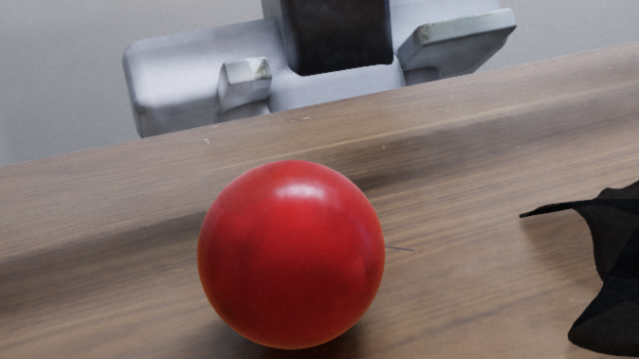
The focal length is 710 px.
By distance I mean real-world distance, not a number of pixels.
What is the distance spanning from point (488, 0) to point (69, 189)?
678 mm

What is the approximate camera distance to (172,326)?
0.327m

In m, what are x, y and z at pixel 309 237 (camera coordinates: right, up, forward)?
(-0.004, -0.021, 0.258)

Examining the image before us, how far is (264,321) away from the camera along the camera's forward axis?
26.5cm

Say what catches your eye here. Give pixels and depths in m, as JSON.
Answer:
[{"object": "red ball", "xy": [319, 277], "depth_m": 0.258}]

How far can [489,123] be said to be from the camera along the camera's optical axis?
52.7 cm

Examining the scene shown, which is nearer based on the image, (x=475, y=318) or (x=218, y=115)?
(x=475, y=318)

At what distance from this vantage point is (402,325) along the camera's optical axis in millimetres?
306

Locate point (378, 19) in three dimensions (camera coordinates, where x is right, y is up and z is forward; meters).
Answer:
(0.075, 0.203, 0.887)

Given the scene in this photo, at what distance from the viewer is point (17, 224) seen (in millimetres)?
456

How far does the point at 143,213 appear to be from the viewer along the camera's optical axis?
44.9 cm

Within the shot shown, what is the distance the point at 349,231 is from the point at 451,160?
220 millimetres

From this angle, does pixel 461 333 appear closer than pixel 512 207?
Yes

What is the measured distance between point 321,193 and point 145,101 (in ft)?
2.059

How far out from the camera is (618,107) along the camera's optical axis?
20.72 inches

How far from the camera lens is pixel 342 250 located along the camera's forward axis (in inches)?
10.32

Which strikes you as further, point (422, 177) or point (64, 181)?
point (64, 181)

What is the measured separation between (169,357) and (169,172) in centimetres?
22.6
